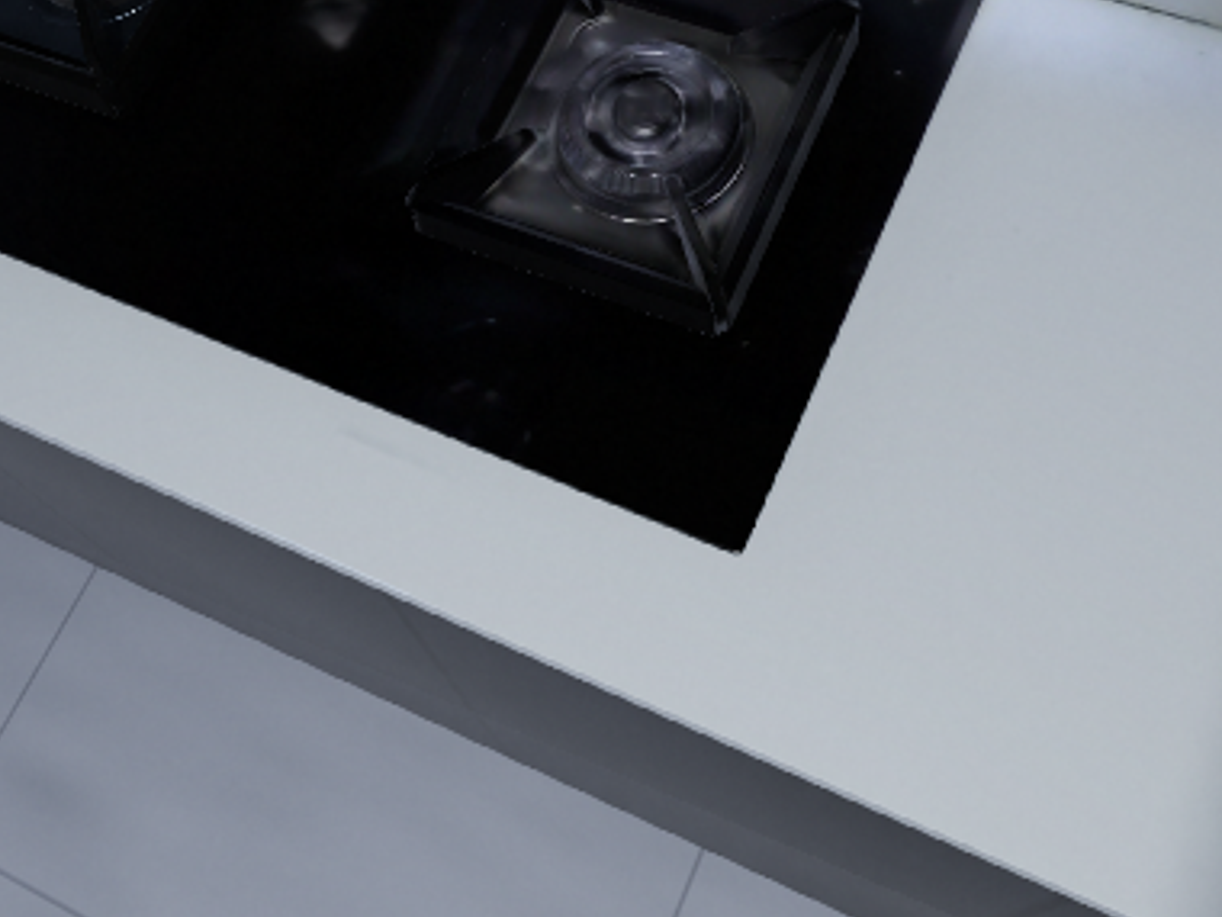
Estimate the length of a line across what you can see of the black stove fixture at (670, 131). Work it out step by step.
Actual span ~ 21.8 cm
Edge pixels: (489, 51), (794, 186)
Span in pixels = sqrt((794 - 489)**2 + (186 - 51)**2) = 334 px
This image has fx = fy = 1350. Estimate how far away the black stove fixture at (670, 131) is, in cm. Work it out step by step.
Depth = focal length * actual span / span in pixels = 1350 * 21.8 / 334 = 88.1 cm
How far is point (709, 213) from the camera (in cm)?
84.9
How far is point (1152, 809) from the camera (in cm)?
69.6
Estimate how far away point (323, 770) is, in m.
1.532
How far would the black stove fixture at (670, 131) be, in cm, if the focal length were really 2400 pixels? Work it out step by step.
Depth = focal length * actual span / span in pixels = 2400 * 21.8 / 334 = 156.6 cm
